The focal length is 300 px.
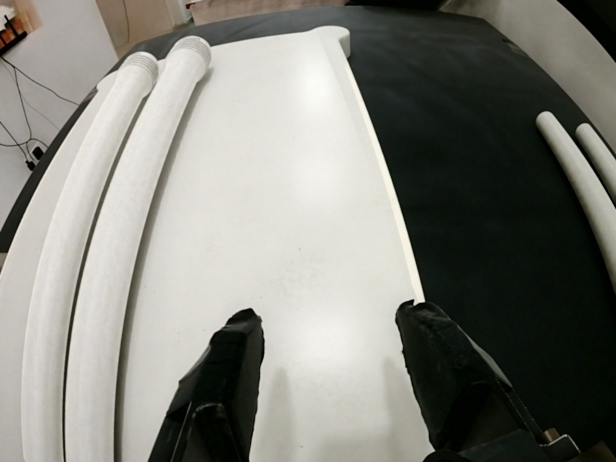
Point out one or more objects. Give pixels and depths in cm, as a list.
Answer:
- white table leg (600, 226): 18.7 cm

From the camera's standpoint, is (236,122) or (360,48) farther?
(360,48)

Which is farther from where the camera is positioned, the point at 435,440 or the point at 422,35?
the point at 422,35

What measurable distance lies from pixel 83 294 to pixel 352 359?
0.509 ft

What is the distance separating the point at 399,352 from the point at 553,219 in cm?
21.6

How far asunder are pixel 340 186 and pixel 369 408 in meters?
0.142

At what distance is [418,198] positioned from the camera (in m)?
0.246

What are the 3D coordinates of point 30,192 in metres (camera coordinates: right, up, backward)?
(-0.411, 0.057, -0.313)

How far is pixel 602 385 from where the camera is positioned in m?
0.135

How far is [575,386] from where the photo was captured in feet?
0.466

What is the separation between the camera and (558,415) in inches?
5.30

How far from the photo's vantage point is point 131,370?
0.146 meters

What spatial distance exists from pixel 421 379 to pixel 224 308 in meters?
0.120

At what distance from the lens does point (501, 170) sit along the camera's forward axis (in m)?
0.259

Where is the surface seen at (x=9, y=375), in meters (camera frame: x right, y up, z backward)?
(-0.239, -0.115, -0.137)

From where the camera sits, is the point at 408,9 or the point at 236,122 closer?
the point at 236,122

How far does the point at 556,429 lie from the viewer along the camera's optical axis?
0.424 ft

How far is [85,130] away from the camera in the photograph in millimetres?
301
